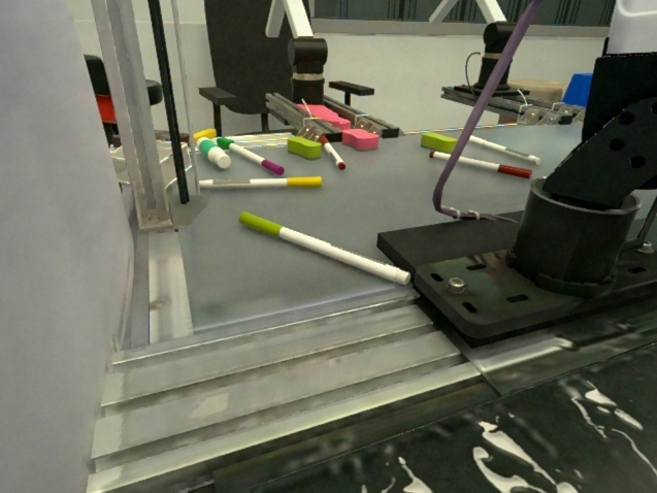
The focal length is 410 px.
The range from the camera to the marker located at <349, 256> is 32.6 centimeters.
In this image, the depth of the pink eraser located at <362, 136> is roughly 62.1 centimeters.
In this image, the depth of the white green cylinder located at <204, 146> is roughly 55.7 centimeters.
The pink eraser located at <362, 136> and the marker located at <349, 256> are 34.6 centimeters apart.
In this image, the depth of the lime eraser located at <302, 148> is roughly 57.8 centimeters.
